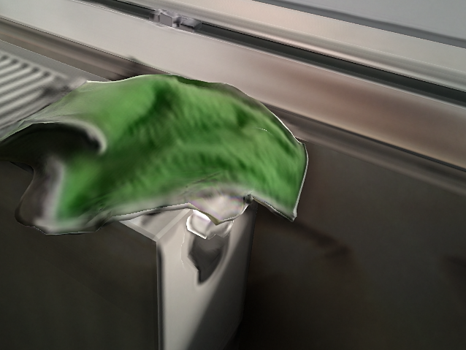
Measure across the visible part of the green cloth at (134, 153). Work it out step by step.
Actual size: about 18.5 cm
Endpoints: (0, 161), (304, 143)
Size in pixels = sqrt((304 - 0)^2 + (161 - 143)^2) = 305 px
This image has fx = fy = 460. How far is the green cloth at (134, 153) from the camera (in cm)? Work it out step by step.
Distance = focal length * actual size / size in pixels = 460 * 18.5 / 305 = 27.9 cm
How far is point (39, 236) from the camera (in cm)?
27.4
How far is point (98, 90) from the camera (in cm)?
29.4
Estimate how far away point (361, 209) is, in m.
0.339
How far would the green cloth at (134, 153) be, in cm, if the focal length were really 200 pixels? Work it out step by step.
Distance = focal length * actual size / size in pixels = 200 * 18.5 / 305 = 12.1 cm
